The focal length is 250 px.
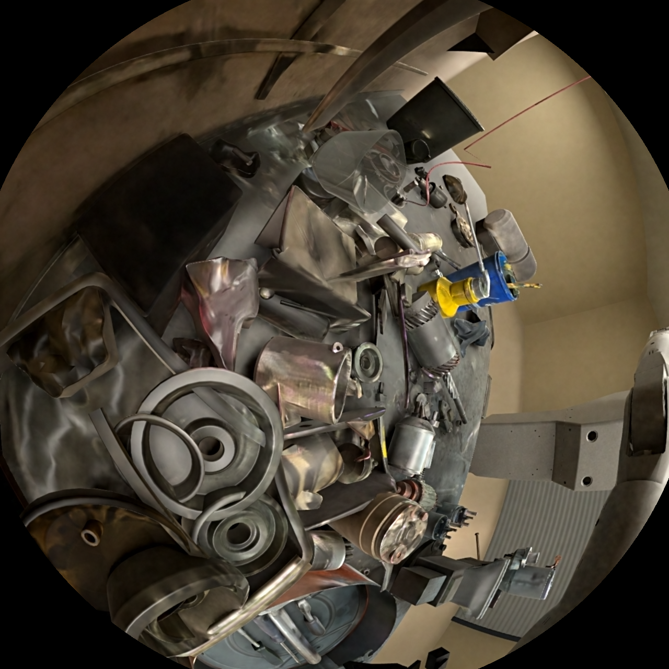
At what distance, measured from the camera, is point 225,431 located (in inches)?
4.77

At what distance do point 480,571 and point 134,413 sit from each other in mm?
595

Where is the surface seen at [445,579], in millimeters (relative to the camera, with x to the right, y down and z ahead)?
(196, 436, 260)

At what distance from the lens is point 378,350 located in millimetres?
325

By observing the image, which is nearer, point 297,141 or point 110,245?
point 110,245

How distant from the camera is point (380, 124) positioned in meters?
0.598

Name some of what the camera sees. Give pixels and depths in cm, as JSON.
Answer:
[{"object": "crumpled brown metal scrap", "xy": [59, 343], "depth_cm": 7.4}, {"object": "grey bench vise", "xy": [472, 581], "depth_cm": 25.7}]

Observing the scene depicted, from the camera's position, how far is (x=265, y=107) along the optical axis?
0.275 m

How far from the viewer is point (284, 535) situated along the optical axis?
12.8cm

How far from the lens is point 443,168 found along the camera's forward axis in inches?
32.13

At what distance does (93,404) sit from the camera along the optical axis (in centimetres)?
10.1

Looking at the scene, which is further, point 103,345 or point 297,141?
point 297,141

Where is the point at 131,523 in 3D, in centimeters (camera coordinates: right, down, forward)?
(-10.8, 10.1, 7.5)

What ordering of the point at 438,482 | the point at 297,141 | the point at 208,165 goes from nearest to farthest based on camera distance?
1. the point at 208,165
2. the point at 297,141
3. the point at 438,482

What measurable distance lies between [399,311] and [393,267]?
119 mm

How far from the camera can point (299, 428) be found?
229mm

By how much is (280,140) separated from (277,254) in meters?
0.339

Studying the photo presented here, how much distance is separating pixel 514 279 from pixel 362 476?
1.705 feet
